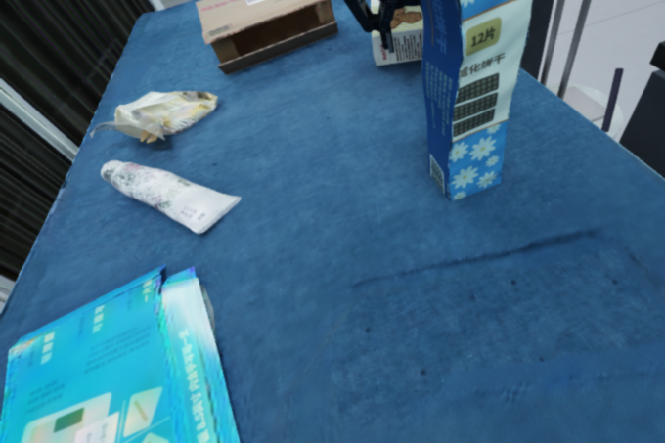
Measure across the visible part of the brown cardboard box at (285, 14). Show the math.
True size ~ 20.4 cm
Edges: (204, 40), (330, 0)
Size in pixels = sqrt((330 - 204)**2 + (40 - 0)**2) = 132 px
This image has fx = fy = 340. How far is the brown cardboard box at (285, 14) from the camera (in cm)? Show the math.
Distance = focal length * true size / size in pixels = 340 * 20.4 / 132 = 52.5 cm
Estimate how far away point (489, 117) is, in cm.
25.6
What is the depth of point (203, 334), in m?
0.266
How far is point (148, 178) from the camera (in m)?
0.383
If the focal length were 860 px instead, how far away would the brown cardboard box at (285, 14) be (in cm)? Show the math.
Distance = focal length * true size / size in pixels = 860 * 20.4 / 132 = 132.9 cm
